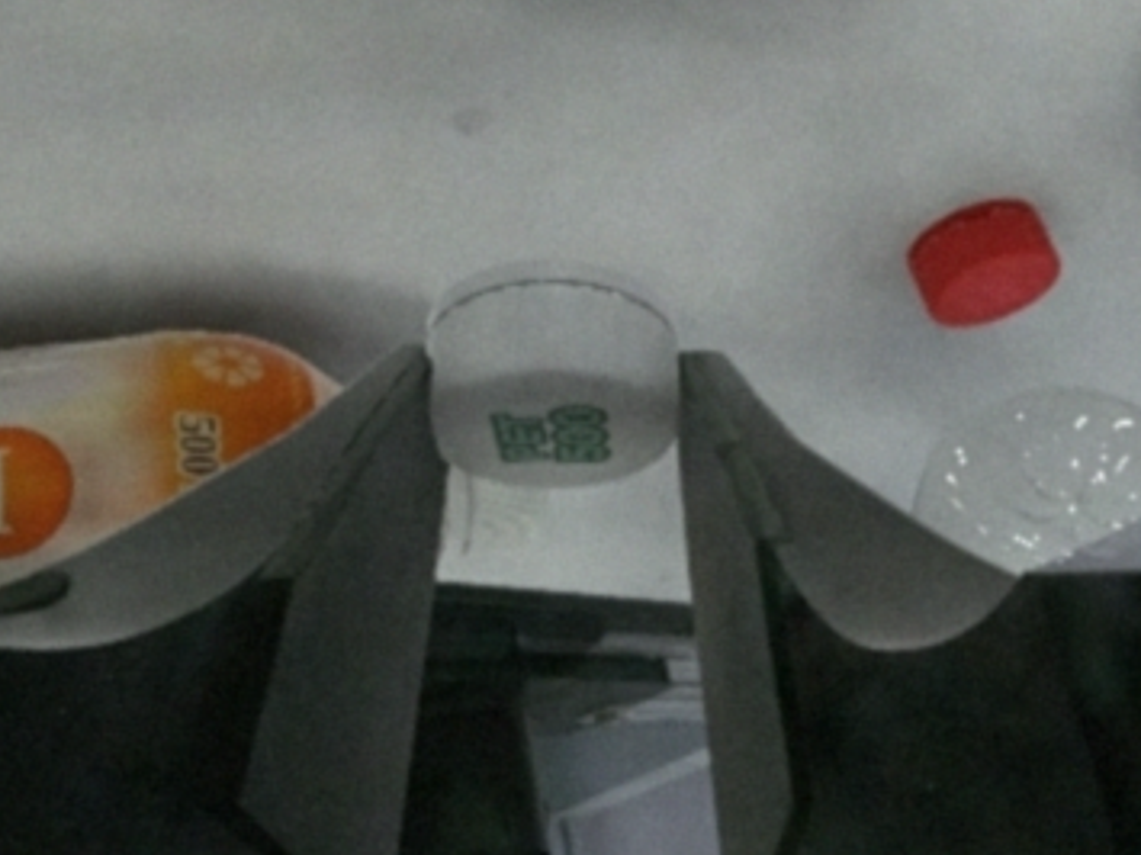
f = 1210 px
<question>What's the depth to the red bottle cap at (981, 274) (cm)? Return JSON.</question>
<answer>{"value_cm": 26.1}</answer>
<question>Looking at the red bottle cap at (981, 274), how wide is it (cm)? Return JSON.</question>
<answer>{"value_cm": 3.1}</answer>
